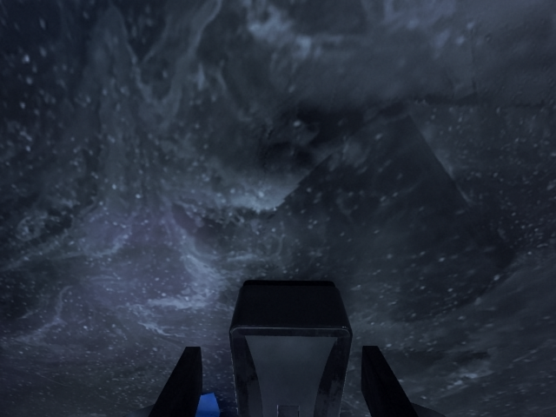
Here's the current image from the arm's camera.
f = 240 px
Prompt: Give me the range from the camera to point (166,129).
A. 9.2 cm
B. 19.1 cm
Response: A

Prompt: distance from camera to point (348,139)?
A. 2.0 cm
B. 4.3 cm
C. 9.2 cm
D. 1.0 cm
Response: C

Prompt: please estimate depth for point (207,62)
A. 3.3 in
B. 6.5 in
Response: A

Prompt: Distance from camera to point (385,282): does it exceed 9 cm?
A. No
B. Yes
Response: B

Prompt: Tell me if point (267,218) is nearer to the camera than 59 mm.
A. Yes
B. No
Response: B

